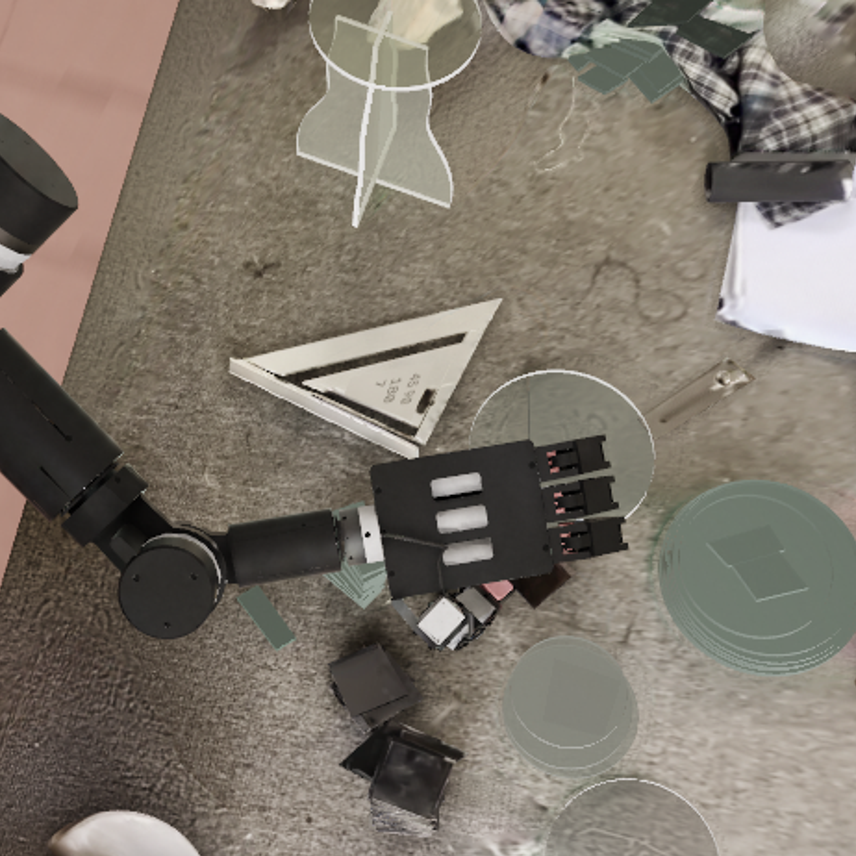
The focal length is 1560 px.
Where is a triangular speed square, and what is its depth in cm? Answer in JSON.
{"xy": [386, 388], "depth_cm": 142.3}
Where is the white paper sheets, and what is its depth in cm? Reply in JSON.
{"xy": [805, 288], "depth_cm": 151.3}
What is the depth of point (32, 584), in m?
1.330
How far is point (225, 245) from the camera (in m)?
1.479
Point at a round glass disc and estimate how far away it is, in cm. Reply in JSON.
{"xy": [610, 851], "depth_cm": 128.1}
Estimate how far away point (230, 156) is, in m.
1.520
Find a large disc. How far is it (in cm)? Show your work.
Position in the image: (708, 588)
Opposite edges: (678, 566), (833, 566)
Span in the image = 833 − 678 = 155 px
Real span ≈ 13.7 cm
Distance from the camera = focal length × real span ÷ span in the image = 1560 × 13.7 ÷ 155 = 137.9 cm
